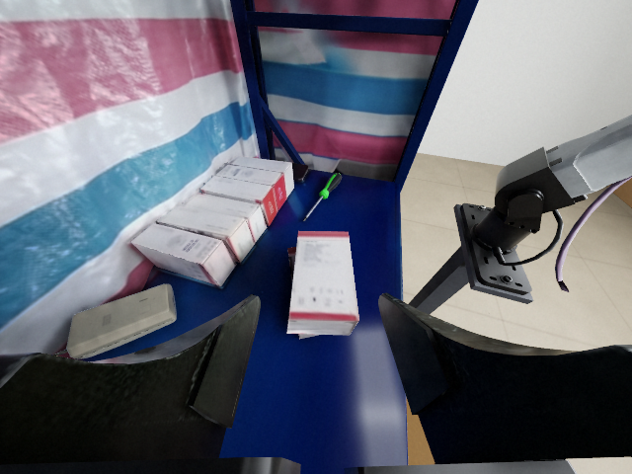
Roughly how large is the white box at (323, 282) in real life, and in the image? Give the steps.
Real size ≈ 12.8 cm
Endpoints: (322, 334), (325, 231)
Size in the image = √((325 − 322)² + (334 − 231)²) = 103 px
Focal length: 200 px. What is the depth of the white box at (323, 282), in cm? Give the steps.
Depth = focal length × real size ÷ size in the image = 200 × 12.8 ÷ 103 = 24.9 cm
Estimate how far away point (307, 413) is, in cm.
22.3
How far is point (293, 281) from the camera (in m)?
0.227
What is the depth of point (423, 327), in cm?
8.6
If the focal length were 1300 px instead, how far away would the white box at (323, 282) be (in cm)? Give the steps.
Depth = focal length × real size ÷ size in the image = 1300 × 12.8 ÷ 103 = 161.6 cm
